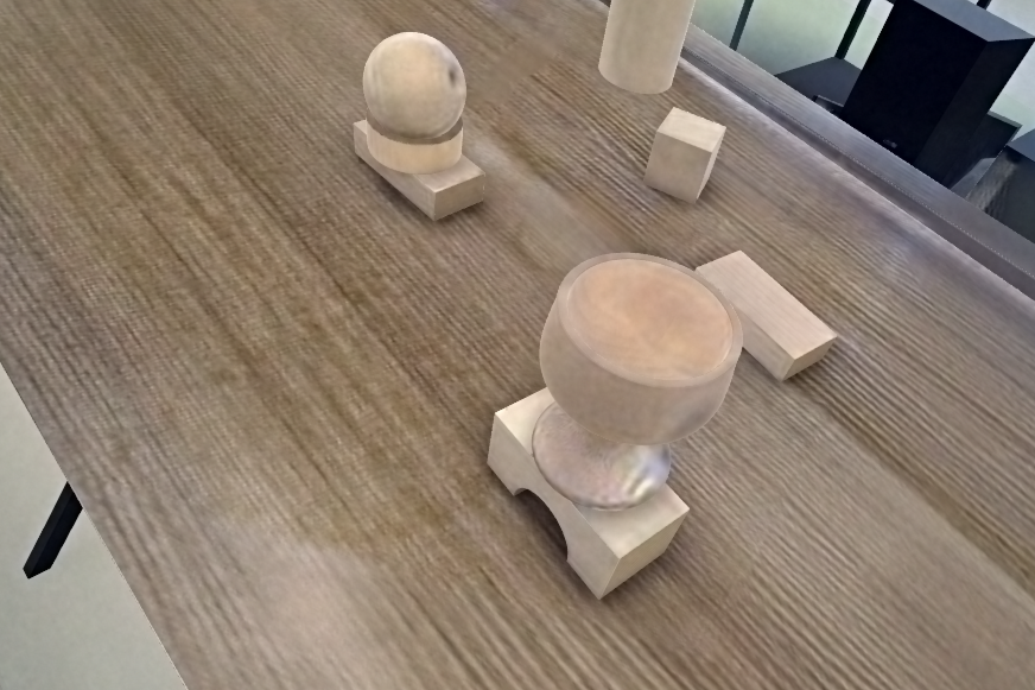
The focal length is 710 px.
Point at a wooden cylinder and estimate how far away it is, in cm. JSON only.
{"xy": [665, 4], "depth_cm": 24.7}
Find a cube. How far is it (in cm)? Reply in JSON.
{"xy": [678, 149], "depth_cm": 34.9}
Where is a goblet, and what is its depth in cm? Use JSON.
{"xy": [601, 364], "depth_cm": 16.1}
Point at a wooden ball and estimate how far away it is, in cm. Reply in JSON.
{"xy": [425, 80], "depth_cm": 28.3}
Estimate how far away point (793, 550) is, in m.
0.248
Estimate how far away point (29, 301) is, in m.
0.250
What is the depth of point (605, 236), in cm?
33.6
